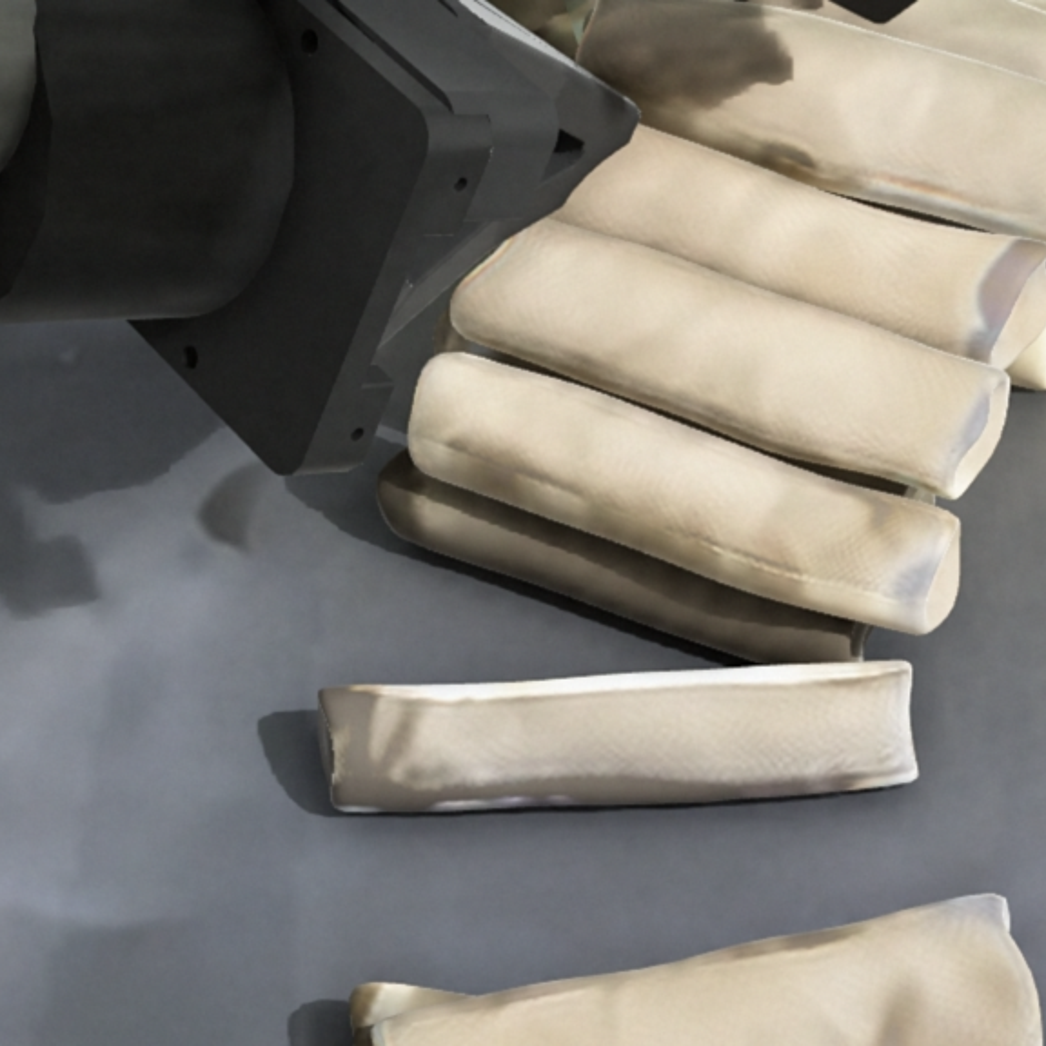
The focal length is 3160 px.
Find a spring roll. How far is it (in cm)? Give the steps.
Pixel: (836, 743)
Edges: (319, 753), (909, 726)
Span in pixels = √((909 - 319)² + (753 - 726)²) = 591 px
Real span ≈ 9.8 cm
Depth = focal length · real span / span in pixels = 3160 · 9.8 / 591 = 52.4 cm
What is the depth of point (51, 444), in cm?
59.8
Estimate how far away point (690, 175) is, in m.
0.562
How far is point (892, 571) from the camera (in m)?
0.522
